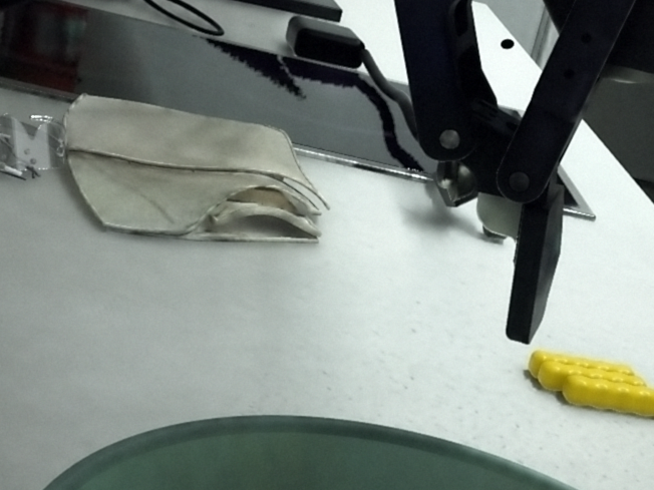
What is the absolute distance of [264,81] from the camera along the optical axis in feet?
3.52

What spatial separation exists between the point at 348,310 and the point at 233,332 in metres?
0.08

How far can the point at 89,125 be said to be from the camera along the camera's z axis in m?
0.79

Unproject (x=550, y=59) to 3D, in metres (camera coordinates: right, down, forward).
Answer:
(0.051, -0.042, 0.310)

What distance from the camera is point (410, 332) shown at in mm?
664

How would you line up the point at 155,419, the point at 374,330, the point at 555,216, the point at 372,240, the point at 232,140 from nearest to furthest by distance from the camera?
the point at 555,216, the point at 155,419, the point at 374,330, the point at 372,240, the point at 232,140

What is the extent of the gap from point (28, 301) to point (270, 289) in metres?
0.13

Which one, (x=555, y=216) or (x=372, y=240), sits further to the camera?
(x=372, y=240)

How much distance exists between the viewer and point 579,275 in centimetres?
81.6

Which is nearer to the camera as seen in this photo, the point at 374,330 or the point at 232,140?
the point at 374,330

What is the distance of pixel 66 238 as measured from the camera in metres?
0.67

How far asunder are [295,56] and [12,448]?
762mm

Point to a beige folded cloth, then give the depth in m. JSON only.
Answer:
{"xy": [229, 184], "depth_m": 0.744}

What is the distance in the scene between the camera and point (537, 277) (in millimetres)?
335

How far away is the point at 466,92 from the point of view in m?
0.35

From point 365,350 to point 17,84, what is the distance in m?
0.37

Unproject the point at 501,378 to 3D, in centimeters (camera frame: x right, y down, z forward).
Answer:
(8.1, 6.2, 63.6)

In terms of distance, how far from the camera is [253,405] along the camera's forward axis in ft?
1.80
